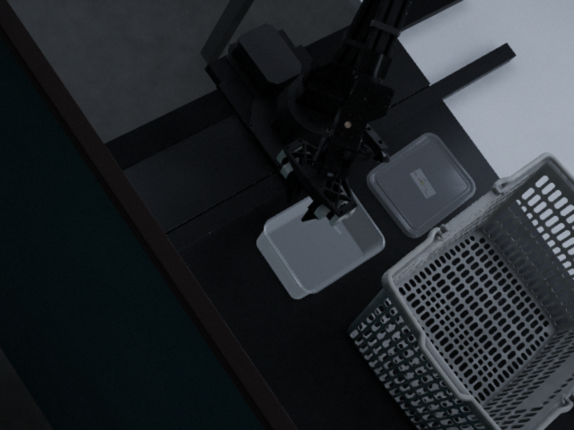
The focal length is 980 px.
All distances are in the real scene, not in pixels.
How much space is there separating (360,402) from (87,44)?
53.56 inches

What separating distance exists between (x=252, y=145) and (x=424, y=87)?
0.42 m

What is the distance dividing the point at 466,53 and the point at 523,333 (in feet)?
2.04

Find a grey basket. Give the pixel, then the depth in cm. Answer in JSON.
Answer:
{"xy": [546, 390], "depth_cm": 158.8}

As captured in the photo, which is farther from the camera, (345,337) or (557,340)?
(557,340)

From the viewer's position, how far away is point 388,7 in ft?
4.87

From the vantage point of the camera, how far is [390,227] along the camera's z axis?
179.8 centimetres

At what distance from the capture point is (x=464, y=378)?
5.674 feet

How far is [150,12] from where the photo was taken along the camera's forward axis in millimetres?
2678

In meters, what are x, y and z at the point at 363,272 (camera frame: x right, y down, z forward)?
(0.136, 0.102, 1.739)

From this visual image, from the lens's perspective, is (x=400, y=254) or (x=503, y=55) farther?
(x=503, y=55)

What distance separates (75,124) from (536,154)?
3.543 feet

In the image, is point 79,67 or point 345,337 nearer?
point 345,337

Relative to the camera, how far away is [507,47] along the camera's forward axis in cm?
208.8

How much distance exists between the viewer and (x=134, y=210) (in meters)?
1.30

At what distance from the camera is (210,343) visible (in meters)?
1.28

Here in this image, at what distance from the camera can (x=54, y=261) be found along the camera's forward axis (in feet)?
5.28

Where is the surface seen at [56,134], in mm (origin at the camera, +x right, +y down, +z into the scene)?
(-321, -112, 1364)
